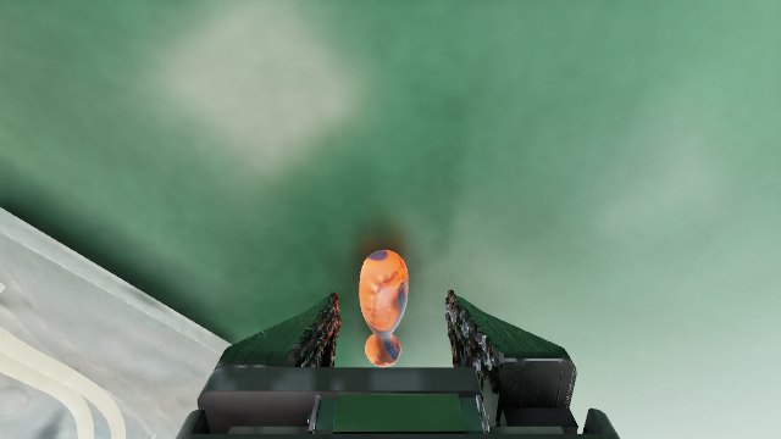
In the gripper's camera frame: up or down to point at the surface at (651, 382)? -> down
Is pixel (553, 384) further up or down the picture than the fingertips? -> down
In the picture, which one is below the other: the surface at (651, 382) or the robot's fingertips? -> the surface at (651, 382)
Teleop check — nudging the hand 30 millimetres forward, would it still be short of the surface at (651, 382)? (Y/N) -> Y
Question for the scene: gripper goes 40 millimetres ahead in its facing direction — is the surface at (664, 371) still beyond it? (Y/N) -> Y
